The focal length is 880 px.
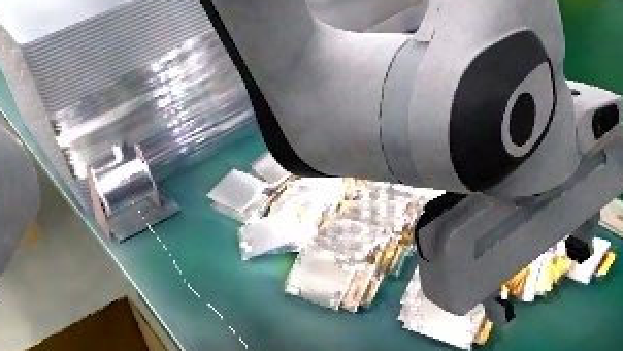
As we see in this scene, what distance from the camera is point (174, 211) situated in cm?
106.9

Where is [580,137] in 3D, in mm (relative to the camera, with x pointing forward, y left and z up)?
(614, -188, 27)

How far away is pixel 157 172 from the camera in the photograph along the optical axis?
3.743 ft

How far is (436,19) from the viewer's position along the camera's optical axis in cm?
52.2

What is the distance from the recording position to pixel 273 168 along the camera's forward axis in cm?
108.6

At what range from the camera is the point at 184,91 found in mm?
1117

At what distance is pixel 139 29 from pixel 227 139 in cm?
20.2

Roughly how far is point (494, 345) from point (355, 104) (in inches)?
13.74

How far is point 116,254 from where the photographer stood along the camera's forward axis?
1.028 meters

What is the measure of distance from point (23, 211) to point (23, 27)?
2.004ft

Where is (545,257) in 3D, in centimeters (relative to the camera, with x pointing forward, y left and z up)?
(83.0, -21.9, -7.5)

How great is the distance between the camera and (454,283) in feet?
2.039

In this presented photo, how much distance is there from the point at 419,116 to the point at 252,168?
623 mm

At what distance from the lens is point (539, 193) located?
2.005ft

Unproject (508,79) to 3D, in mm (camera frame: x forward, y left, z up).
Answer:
(496, -112, 55)

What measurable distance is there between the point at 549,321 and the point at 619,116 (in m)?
0.225

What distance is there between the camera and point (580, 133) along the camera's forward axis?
61.4 cm
